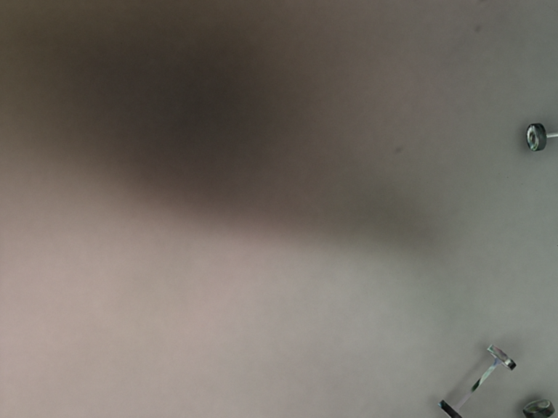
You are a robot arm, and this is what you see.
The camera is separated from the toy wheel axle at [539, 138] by 19 cm.
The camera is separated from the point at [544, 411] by 18 cm.
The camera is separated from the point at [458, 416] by 18 cm.
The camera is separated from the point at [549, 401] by 19 cm.
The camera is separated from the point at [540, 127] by 19 cm.
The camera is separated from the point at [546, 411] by 18 cm.
